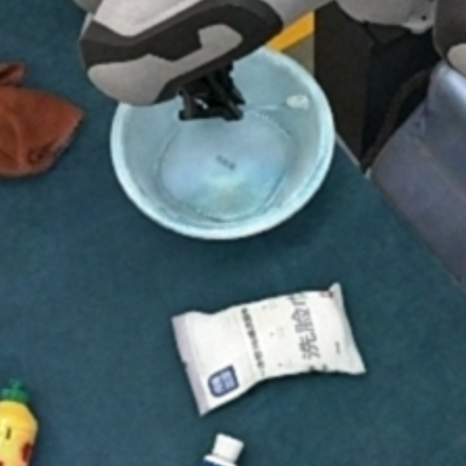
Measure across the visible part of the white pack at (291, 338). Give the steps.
Actual size ≈ 19.3 cm
Edge pixels: (185, 366), (349, 323)
Apparent size = √((349 − 185)² + (366 − 323)²) = 170 px
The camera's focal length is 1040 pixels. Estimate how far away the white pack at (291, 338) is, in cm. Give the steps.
Distance from the camera = focal length × actual size / apparent size = 1040 × 19.3 / 170 = 118.1 cm
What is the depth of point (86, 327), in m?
1.207
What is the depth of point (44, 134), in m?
1.288
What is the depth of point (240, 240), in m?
1.263
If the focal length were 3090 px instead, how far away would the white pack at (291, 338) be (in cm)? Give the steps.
Distance from the camera = focal length × actual size / apparent size = 3090 × 19.3 / 170 = 350.8 cm
